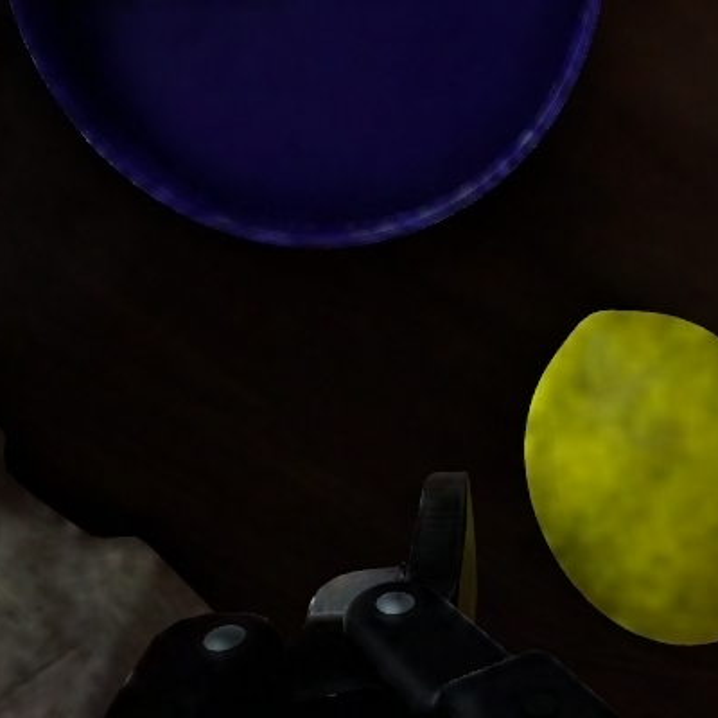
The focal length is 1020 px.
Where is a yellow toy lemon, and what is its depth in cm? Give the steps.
Location: (614, 469)
Opposite edges: (665, 314), (665, 642)
Span in the image = 642 − 314 = 328 px
Real span ≈ 5.4 cm
Distance = focal length × real span ÷ span in the image = 1020 × 5.4 ÷ 328 = 16.8 cm
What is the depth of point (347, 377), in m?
0.193
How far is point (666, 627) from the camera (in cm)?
16.6
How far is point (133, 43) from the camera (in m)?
0.172
